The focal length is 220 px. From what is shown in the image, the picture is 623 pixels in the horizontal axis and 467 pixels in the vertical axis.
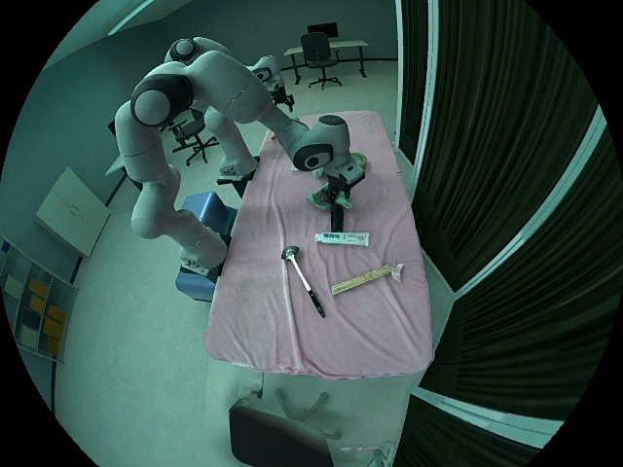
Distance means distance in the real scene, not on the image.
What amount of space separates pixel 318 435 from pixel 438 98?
144.8cm

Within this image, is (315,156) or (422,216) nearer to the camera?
(315,156)

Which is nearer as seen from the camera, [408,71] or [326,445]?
[326,445]

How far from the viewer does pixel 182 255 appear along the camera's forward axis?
71.9cm

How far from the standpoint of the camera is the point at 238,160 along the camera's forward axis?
3.108ft

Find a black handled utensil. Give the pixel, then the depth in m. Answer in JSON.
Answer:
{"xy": [289, 254], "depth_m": 0.700}

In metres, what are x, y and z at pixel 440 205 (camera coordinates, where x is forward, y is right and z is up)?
(1.027, 0.696, 0.150)

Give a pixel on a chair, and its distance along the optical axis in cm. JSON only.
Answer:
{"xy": [274, 433], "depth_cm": 60.4}

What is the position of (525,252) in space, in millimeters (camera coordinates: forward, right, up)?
(502, 755, -67)

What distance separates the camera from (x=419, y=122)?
1.44 meters

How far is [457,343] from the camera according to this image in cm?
76.6

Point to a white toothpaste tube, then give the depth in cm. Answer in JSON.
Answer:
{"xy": [360, 237], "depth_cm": 72.6}

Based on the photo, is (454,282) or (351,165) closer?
(351,165)

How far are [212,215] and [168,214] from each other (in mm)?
480

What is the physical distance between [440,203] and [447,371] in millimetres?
839

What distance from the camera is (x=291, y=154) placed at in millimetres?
540

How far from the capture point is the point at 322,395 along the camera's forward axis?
1.00 metres

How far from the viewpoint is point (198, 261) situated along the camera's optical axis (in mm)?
689

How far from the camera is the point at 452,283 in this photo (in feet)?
3.80

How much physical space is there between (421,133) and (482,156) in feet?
1.18
